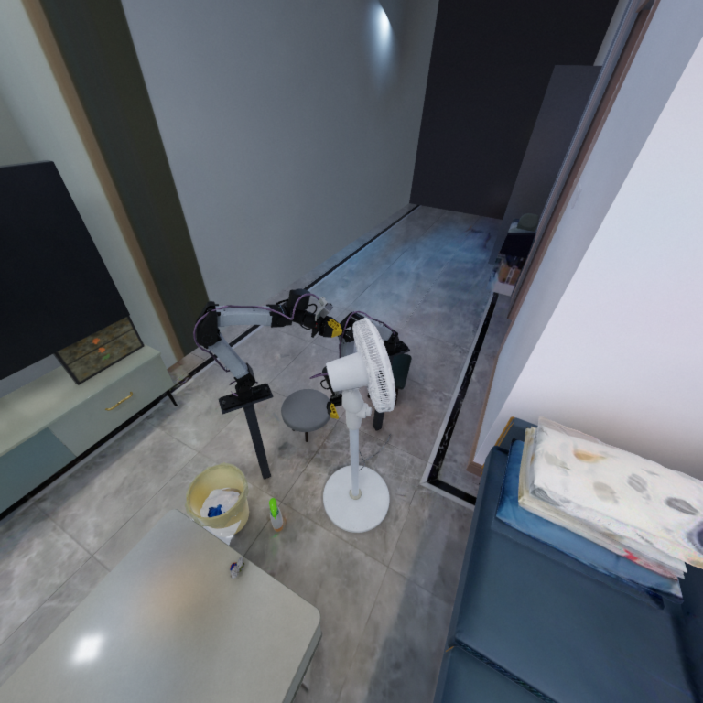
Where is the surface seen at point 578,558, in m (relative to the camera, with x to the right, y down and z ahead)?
(0.782, 0.716, 1.076)

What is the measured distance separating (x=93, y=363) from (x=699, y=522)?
2.54 m

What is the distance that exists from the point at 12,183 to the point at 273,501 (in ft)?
5.22

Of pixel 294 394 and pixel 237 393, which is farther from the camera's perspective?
pixel 294 394

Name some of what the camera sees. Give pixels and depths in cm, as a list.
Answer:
- folded cream blanket (533, 505): 108.8 cm
- cream waste bin (230, 517): 134.7 cm
- folded blue blanket (620, 579): 103.6 cm
- folded white quilt (644, 488): 100.2 cm
- white pedestal fan (363, 512): 157.9 cm
- small grey round stool (302, 403): 175.6 cm

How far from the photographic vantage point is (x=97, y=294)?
1.51 metres

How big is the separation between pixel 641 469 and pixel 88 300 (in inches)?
92.80

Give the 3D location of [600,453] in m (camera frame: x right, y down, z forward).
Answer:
(0.880, 0.361, 1.104)

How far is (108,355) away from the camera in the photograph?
169.7cm

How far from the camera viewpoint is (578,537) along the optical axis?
1.05 metres

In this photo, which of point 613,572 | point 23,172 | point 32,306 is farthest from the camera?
point 32,306

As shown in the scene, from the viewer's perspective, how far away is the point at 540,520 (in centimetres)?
109.3

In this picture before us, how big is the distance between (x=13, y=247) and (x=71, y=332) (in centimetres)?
41.0

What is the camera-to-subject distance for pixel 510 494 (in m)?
1.16

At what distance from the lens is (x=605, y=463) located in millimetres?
1072

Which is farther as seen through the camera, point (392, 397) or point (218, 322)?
point (218, 322)

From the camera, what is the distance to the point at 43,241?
49.97 inches

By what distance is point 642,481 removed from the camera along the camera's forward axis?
1.02 meters
